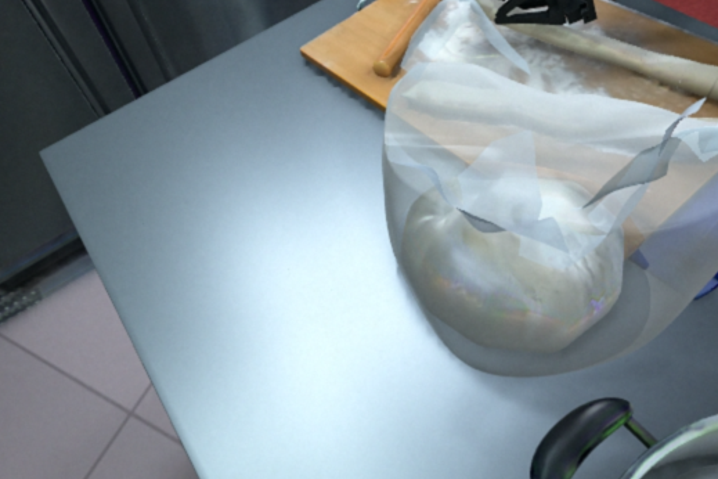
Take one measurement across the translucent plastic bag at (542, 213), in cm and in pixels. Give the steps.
True size ≈ 26.0 cm
Endpoints: (381, 144), (706, 284)
Size in pixels = √((706 - 381)² + (284 - 144)²) = 354 px
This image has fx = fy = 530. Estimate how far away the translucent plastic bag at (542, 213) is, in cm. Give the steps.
Depth = focal length × true size / size in pixels = 530 × 26.0 / 354 = 38.9 cm
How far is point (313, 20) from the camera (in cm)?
81.6
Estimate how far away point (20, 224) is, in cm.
145.4
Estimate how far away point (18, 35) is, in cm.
114.9
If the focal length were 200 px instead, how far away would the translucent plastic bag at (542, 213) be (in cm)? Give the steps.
Depth = focal length × true size / size in pixels = 200 × 26.0 / 354 = 14.7 cm
